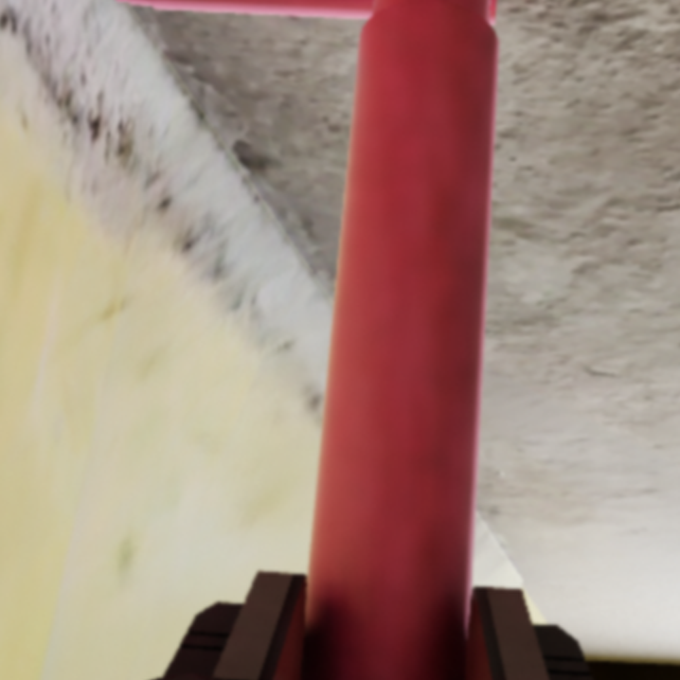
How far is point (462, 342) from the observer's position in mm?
165

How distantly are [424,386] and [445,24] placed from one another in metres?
0.063

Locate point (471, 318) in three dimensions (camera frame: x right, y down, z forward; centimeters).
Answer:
(2.0, -0.3, 16.7)

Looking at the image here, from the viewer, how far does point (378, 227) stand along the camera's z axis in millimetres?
170

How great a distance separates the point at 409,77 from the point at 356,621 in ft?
0.286

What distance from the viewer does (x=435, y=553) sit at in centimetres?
15.1

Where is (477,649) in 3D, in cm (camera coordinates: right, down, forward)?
(1.8, 4.0, 13.7)

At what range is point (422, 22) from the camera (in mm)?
182

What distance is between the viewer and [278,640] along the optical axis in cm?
12.7

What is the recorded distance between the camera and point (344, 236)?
17.7 centimetres

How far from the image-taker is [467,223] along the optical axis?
0.172 metres

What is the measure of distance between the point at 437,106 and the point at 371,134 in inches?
0.45

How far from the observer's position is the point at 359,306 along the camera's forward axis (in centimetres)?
16.7

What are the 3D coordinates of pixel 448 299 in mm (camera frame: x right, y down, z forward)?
(17, -6, 165)

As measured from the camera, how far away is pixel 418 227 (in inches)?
6.63
